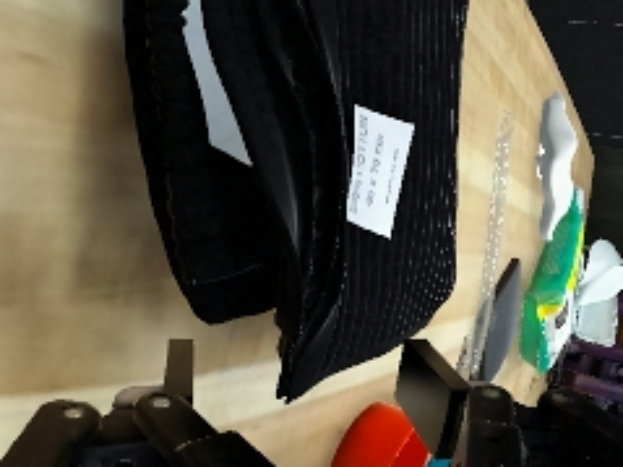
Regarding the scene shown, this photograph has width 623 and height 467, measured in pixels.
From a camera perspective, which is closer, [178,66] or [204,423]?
[204,423]

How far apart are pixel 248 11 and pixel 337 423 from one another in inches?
9.12

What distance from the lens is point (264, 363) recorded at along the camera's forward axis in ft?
0.748

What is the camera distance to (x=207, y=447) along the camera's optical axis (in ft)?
0.294

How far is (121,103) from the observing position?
0.146m

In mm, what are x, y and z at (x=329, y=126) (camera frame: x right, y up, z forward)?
(6, 31, 160)

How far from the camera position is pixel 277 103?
0.154m

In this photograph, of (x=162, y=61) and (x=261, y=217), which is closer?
(x=162, y=61)

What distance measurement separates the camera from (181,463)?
0.298 ft

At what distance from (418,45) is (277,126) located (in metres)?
0.086

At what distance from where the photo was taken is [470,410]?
0.390ft

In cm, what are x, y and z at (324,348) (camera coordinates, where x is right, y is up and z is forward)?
(0.5, -4.0, 18.8)

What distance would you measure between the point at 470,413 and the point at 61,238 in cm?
11.4

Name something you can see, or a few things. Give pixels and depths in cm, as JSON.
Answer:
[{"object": "crumpled white wipe", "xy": [553, 136], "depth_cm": 56.3}, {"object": "clear plastic tube", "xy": [499, 181], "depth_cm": 45.0}]

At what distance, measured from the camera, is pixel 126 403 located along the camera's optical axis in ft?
0.393

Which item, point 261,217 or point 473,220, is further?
point 473,220

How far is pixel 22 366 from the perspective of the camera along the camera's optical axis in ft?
0.437

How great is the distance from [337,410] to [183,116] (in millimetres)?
217
